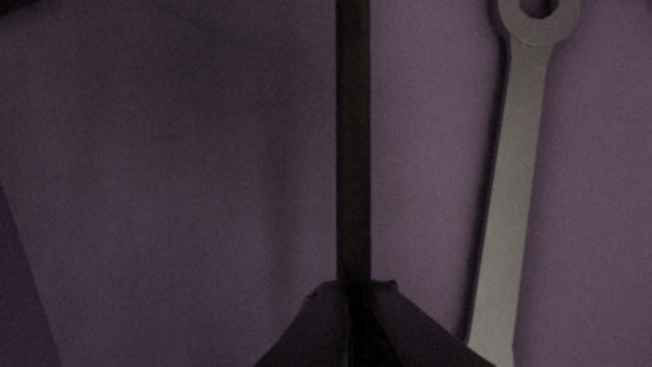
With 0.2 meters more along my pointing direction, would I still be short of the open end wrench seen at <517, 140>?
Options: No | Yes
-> No
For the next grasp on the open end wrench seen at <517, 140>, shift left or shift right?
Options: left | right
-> right
